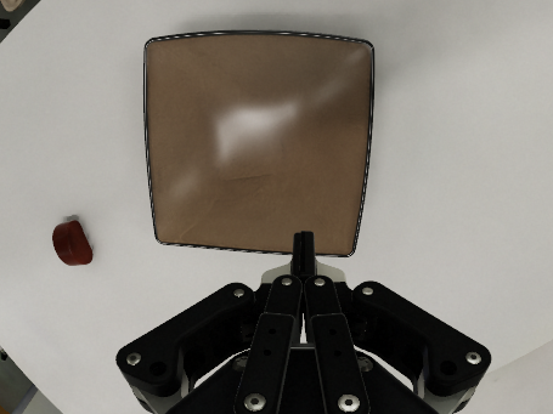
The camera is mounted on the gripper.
**From the camera, how far is the square plate near x=285, y=160? (in inches) Leave out the unit.**
14.1

**What's the straight distance from the square plate near x=285, y=160 over to the spot at x=445, y=27? (in inches) Leave out the unit.**
8.8

**how far away is the spot at x=470, y=71 from the camera in this shot
(in inches) Leave out the unit.**
12.8

